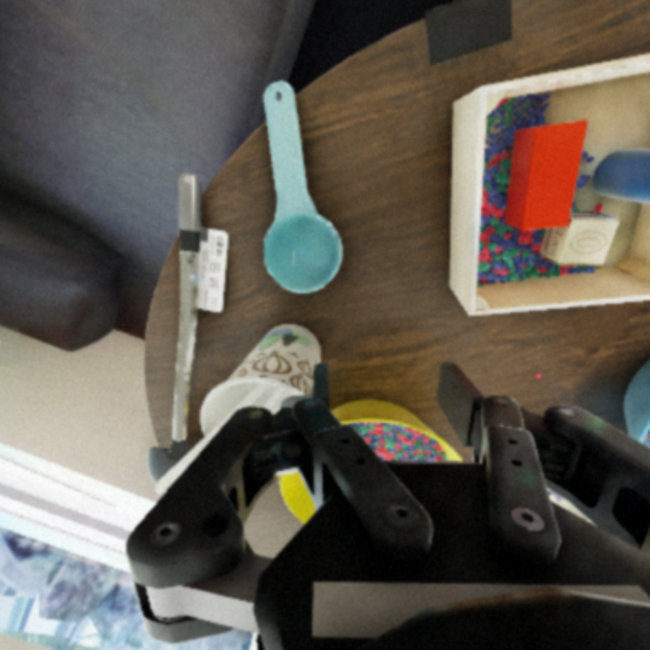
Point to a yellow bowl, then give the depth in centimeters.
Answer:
[379, 412], 30.1 centimeters

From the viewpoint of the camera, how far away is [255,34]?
0.768 metres

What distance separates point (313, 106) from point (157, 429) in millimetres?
368

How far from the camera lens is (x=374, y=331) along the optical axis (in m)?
0.321

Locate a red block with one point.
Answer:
(531, 193)

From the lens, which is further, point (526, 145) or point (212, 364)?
point (212, 364)

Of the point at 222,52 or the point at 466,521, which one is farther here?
the point at 222,52

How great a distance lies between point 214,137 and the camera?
0.855 meters

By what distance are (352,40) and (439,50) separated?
3.473 feet

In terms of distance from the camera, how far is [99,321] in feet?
3.279

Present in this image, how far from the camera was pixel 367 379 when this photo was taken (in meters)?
0.344

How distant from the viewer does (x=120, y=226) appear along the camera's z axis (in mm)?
959

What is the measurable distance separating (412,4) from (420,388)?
3.864 feet

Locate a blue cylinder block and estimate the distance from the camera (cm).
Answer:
[645, 169], 20.3 cm

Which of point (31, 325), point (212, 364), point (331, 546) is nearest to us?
point (331, 546)

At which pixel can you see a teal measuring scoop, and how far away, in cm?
(313, 243), 28.7 cm

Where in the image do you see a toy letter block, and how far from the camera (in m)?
(582, 237), 0.234 m

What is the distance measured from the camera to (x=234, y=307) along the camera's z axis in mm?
323

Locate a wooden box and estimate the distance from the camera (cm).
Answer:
(618,94), 22.9 cm

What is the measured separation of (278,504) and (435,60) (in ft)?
1.550

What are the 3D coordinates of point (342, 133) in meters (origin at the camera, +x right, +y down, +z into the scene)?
(0.011, -0.135, 0.256)

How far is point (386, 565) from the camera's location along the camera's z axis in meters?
0.066

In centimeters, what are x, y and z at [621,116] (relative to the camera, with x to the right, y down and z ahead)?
(19.0, -13.2, 23.3)
